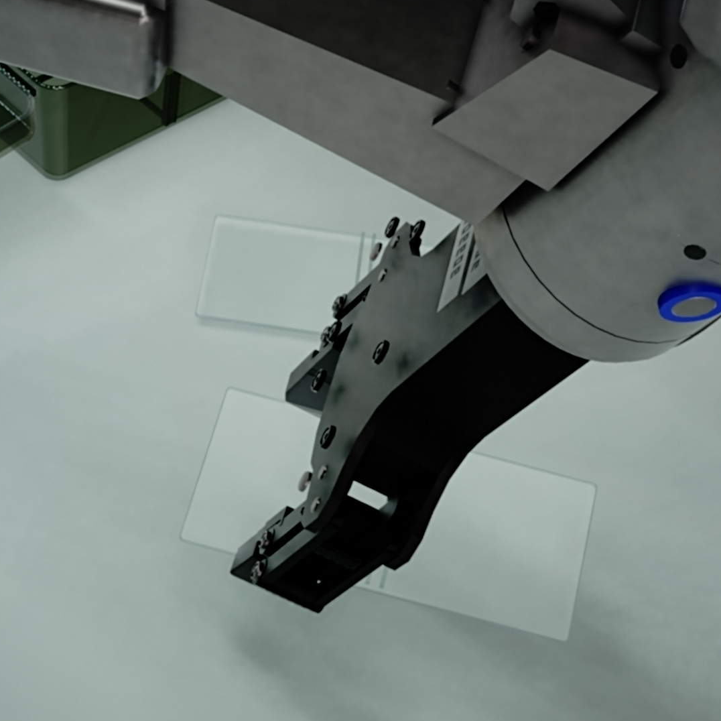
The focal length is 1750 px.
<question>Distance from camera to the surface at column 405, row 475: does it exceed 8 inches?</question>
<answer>yes</answer>
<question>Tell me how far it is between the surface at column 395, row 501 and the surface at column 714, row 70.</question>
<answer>6 inches</answer>
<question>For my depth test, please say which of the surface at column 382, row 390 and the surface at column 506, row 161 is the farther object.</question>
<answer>the surface at column 382, row 390</answer>
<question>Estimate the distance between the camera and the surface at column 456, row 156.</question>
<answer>13 inches</answer>
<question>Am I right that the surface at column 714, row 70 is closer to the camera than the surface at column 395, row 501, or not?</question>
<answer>yes</answer>
